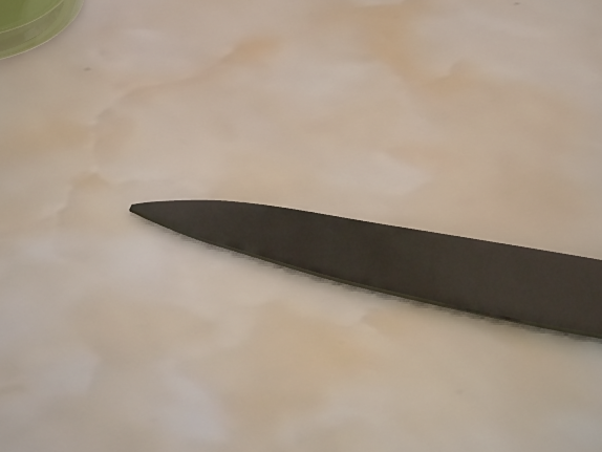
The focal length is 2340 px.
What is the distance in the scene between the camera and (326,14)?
1.665ft

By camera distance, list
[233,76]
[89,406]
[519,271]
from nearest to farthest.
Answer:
[89,406] < [519,271] < [233,76]

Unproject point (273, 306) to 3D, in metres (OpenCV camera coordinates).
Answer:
(-0.005, 0.015, 0.421)

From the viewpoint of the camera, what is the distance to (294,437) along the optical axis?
0.393 m

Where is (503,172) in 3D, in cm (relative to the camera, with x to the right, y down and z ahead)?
(4.0, -1.1, 46.3)

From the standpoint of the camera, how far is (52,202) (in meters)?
0.442

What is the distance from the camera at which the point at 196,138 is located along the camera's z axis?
0.464m

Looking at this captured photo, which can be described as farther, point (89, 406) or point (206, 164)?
point (206, 164)

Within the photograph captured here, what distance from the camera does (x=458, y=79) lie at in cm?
49.0

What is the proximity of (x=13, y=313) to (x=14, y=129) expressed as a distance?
59 mm

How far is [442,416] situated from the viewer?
0.400 m

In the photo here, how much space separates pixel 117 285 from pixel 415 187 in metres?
0.067

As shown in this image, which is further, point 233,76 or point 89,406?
point 233,76

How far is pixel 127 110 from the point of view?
470 millimetres

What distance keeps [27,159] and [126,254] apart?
0.116 ft

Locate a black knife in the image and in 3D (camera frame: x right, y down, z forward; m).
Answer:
[475,281], at (0.032, 0.010, 0.428)

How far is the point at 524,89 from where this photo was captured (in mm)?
488

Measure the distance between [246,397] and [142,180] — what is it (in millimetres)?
67
